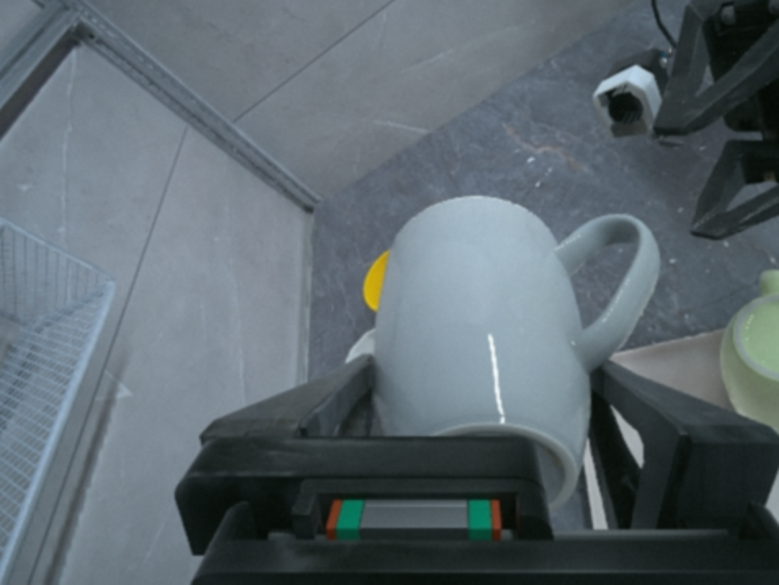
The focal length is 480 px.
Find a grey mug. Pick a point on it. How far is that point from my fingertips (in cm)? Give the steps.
Where the fingertips would meet: pixel (479, 369), depth ~ 18.1 cm
Grey mug: pixel (458, 262), depth ~ 16.3 cm
Ahead = object depth - fingertip depth = 16.3 - 18.1 = -1.8 cm
Right of the fingertips ~ -0.8 cm
Down from the fingertips ~ -4.0 cm
Distance = sqrt(ahead**2 + right**2 + down**2) = sqrt((-1.8)**2 + (-0.8)**2 + (-4.0)**2) = 4.5 cm
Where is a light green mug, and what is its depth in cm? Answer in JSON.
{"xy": [765, 378], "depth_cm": 28.2}
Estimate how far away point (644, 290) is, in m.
0.161
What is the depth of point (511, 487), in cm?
8.9
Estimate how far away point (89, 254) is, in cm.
50.8
